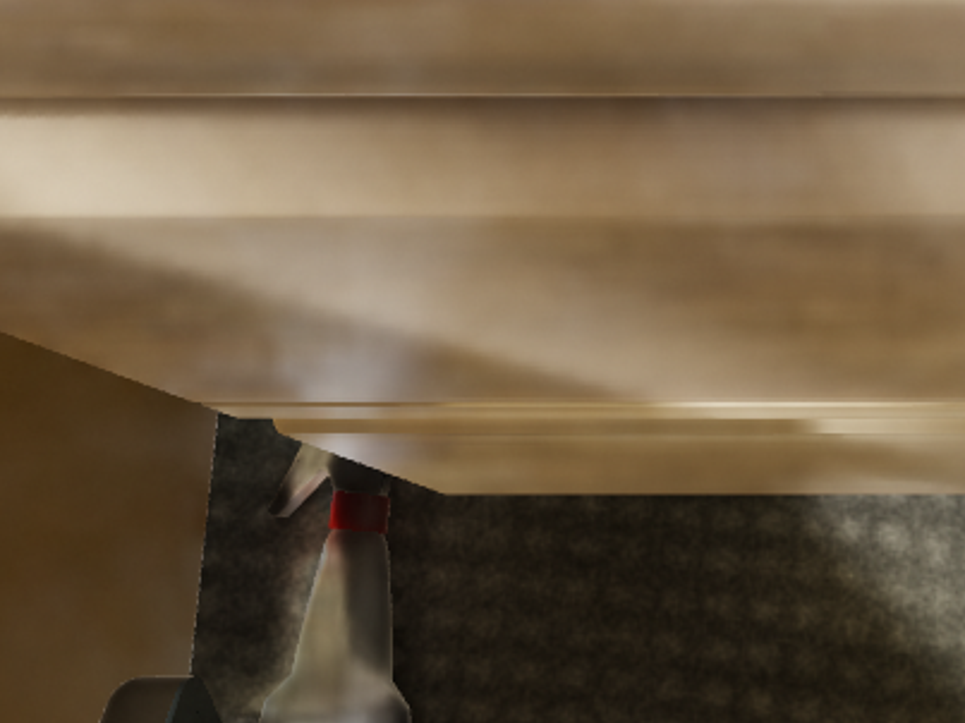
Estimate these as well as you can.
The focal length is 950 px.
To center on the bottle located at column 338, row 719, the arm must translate left.
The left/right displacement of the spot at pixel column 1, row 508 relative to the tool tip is 0.184 m left.
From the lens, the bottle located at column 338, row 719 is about 0.487 m away.
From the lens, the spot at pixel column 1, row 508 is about 0.285 m away.
